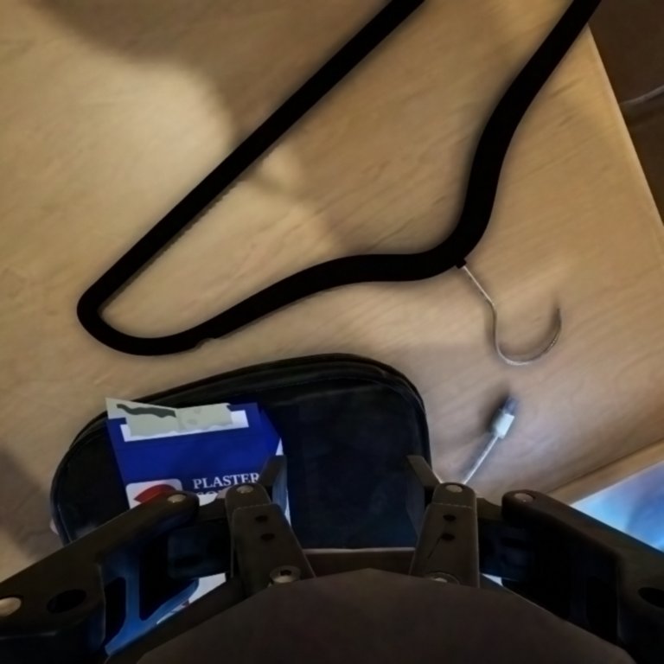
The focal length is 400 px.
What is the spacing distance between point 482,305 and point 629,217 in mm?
109

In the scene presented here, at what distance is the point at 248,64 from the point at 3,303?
0.226 meters

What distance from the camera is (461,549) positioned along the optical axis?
0.077m

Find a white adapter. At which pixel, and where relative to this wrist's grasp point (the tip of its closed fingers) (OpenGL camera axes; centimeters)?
(505, 422), offset (11.6, -0.2, -11.1)

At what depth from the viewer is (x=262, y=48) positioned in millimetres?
240

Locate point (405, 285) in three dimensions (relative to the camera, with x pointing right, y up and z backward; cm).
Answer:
(4.9, 3.1, -26.7)

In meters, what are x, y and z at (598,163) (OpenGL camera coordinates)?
(0.170, 0.107, -0.252)

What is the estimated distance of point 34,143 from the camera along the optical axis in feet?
0.821

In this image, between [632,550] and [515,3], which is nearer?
[632,550]

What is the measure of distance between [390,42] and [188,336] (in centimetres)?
22.3

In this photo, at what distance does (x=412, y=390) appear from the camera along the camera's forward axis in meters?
0.247

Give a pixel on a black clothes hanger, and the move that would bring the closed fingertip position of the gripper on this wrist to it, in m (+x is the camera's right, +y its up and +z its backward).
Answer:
(206, 188), offset (-0.084, 0.150, -0.083)

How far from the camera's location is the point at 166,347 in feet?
0.880

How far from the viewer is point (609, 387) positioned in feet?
0.919

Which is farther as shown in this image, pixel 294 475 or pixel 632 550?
pixel 294 475

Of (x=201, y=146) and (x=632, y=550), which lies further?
(x=201, y=146)

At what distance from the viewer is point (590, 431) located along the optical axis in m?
0.286

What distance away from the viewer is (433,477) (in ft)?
0.442

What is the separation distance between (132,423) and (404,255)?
182 millimetres
